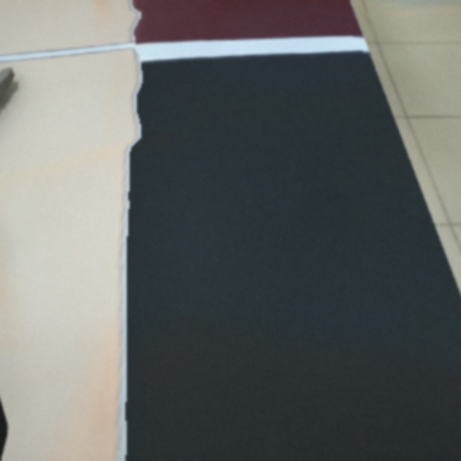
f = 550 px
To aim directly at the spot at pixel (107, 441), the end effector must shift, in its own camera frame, down.
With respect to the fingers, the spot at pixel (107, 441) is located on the left.
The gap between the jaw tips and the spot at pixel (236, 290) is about four inches.
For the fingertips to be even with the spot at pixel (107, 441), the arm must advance two inches.
